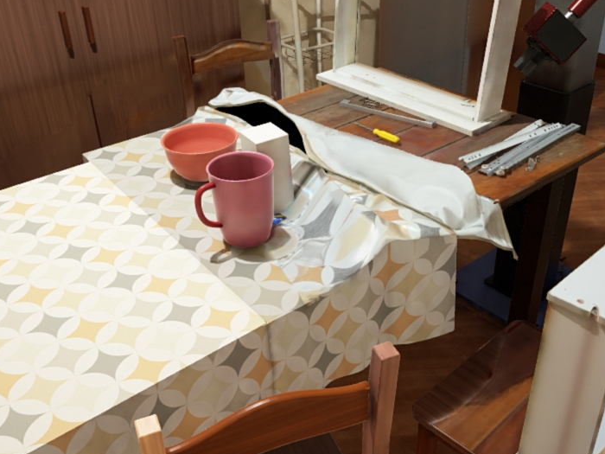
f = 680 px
the chair near x=220, y=53 depth value ... 2.2 m
lens-to-cream wire rack near x=298, y=42 distance ... 3.1 m
the grey drawer slide near x=557, y=134 depth estimate ... 1.7 m
